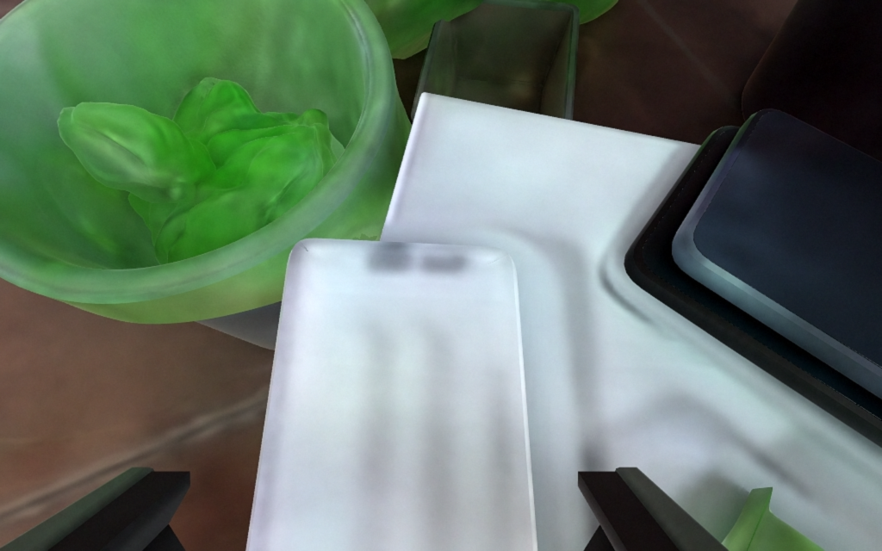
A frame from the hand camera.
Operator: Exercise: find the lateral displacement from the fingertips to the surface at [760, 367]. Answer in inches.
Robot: Right: 4.4 inches
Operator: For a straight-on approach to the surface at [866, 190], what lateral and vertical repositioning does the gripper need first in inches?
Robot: Right: 5.8 inches, up: 2.9 inches
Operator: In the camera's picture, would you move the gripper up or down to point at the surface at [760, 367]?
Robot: Up
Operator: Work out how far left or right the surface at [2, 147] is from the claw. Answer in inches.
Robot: Left: 10.1 inches
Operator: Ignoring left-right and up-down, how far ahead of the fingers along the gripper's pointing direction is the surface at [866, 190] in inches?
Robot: About 1.9 inches
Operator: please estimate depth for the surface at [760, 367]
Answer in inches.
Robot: About 5.7 inches
